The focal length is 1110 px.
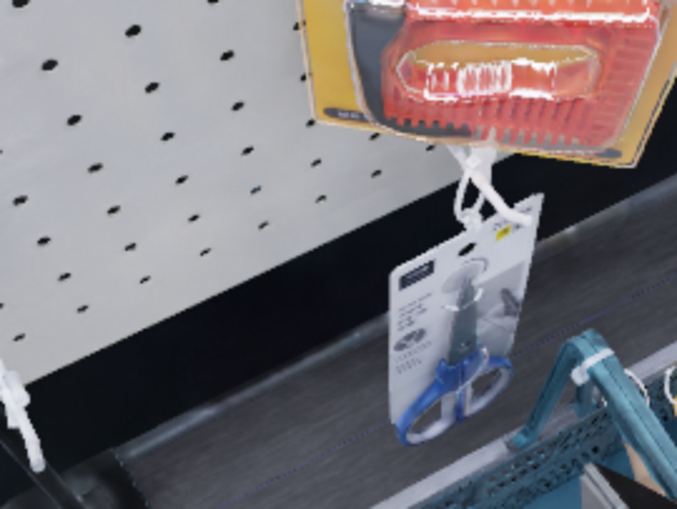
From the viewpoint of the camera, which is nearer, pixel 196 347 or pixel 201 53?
pixel 201 53

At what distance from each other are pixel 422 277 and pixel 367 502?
34.3 centimetres

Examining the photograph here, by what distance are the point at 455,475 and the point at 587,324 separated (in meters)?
0.251

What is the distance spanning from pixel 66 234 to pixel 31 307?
1.81 inches

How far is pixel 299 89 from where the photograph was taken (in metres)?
0.448

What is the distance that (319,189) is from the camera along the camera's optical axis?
512 millimetres

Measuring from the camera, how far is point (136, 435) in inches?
31.16

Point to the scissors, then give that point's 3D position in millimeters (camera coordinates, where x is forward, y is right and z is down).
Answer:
(445, 342), at (533, 52, 42)

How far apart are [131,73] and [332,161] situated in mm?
124

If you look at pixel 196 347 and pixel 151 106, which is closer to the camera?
pixel 151 106

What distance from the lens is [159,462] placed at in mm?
785

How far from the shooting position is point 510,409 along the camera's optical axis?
78.8 cm

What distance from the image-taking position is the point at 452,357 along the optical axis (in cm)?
54.1

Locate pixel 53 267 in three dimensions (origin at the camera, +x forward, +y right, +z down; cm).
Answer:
(46.3, -11.3, 0.6)

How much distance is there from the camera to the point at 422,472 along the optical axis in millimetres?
768

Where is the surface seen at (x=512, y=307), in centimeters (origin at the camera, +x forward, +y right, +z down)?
(53.9, 8.5, 2.6)

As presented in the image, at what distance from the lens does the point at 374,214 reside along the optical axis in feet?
1.822
